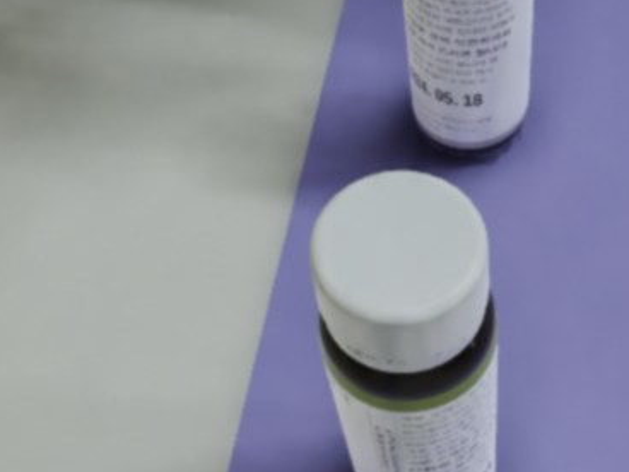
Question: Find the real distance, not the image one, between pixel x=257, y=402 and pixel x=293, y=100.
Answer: 0.072 m.

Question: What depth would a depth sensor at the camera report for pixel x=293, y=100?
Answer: 0.248 m.

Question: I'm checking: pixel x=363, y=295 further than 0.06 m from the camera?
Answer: Yep.

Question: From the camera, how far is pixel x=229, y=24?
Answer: 0.262 m.

